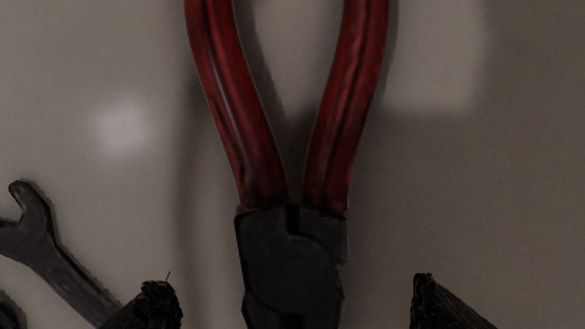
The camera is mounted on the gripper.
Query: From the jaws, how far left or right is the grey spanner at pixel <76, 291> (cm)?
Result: 7 cm left
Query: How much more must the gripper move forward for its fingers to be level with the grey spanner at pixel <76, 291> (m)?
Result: 0.03 m
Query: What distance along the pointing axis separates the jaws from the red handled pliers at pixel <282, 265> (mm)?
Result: 24 mm
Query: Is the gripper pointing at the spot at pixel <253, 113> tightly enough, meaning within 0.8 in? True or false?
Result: false
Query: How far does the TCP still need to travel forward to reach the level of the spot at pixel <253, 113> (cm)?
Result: 3 cm
